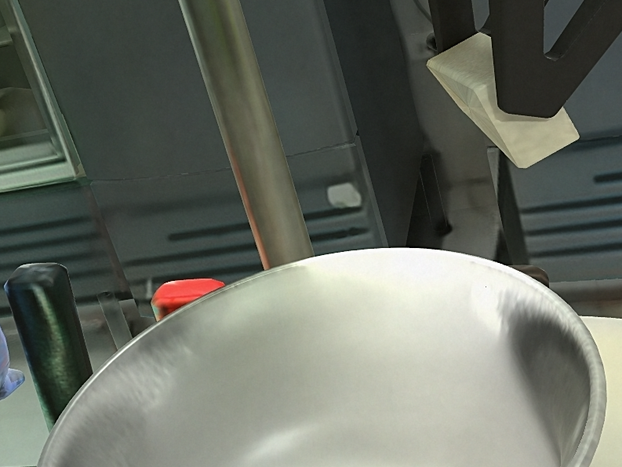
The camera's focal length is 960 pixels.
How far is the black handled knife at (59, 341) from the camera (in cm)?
52.6
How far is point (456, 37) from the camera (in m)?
0.251
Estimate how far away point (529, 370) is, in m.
0.308
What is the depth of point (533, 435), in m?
0.322
